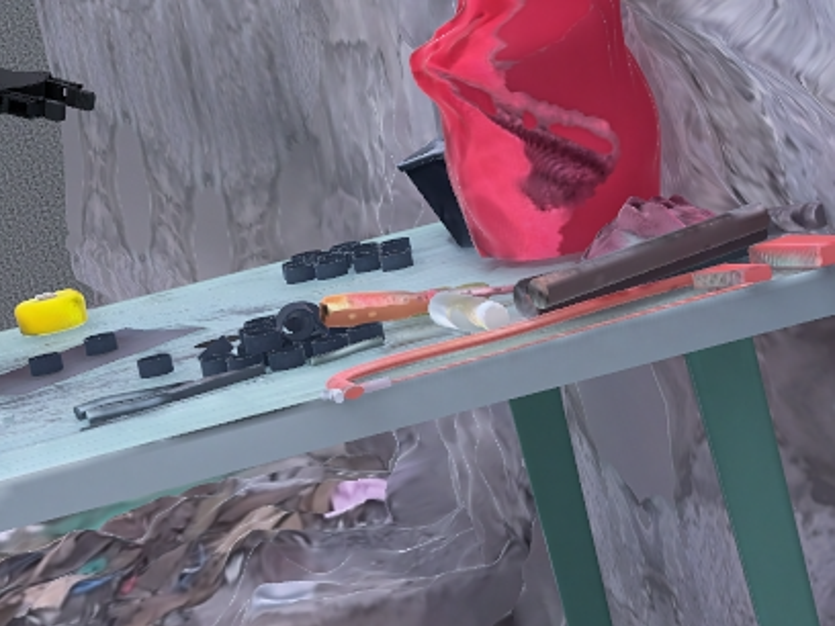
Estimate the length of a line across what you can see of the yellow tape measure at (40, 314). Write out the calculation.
Actual size ≈ 6.7 cm
Edge pixels: (16, 321), (85, 304)
Size in pixels = √((85 − 16)² + (321 − 304)²) = 71 px
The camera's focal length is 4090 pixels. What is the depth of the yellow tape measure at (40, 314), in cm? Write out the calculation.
Distance from the camera = focal length × actual size / size in pixels = 4090 × 6.7 / 71 = 386.0 cm
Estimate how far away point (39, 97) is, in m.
3.91
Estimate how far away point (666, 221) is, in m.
3.42
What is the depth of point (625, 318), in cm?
314.0
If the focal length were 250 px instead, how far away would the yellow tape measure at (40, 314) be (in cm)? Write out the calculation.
Distance from the camera = focal length × actual size / size in pixels = 250 × 6.7 / 71 = 23.6 cm
